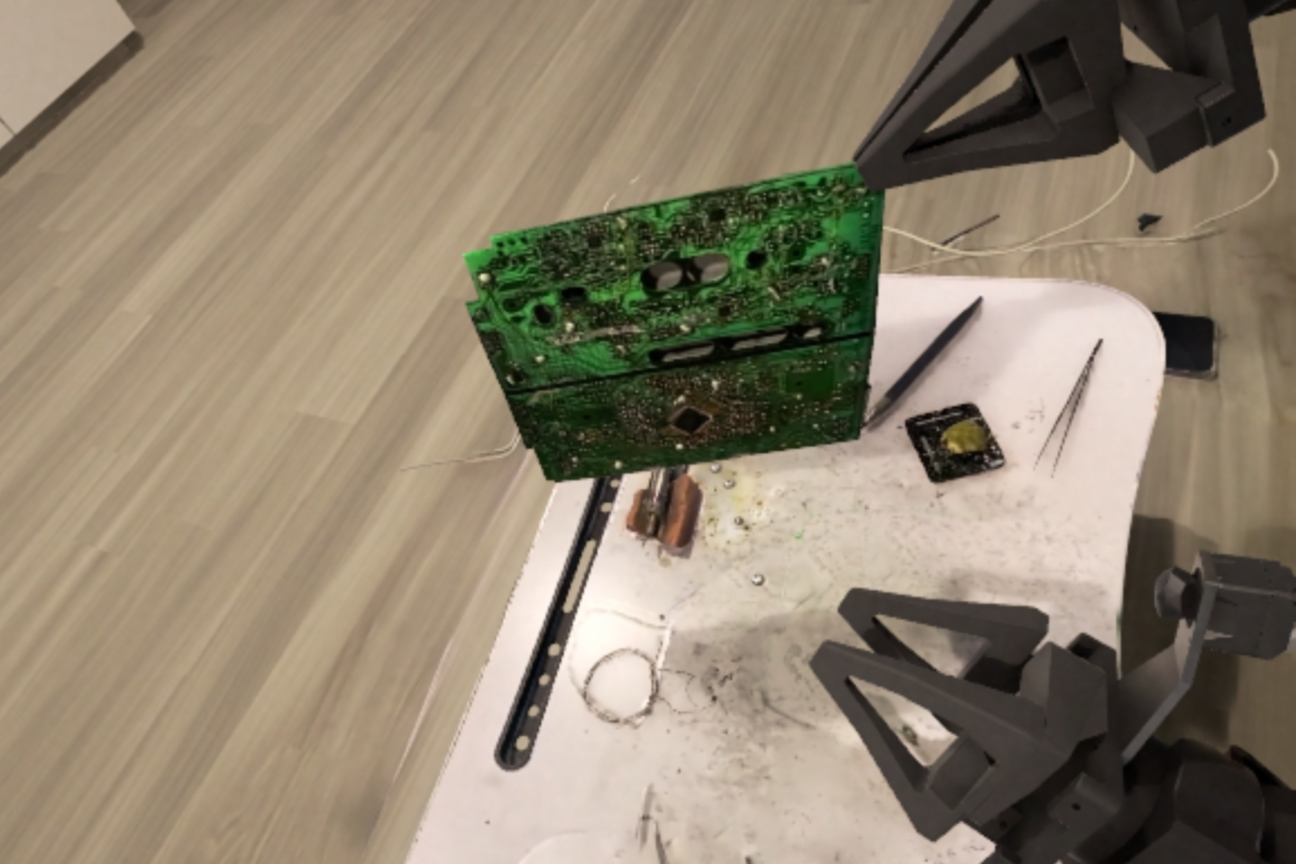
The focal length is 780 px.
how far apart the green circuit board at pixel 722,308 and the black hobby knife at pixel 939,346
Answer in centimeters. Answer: 29.9
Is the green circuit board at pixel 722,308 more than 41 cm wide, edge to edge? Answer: No
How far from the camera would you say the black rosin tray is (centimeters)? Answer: 51.7
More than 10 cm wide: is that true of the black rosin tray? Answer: No
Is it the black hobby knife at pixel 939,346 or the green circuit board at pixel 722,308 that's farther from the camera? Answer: black hobby knife
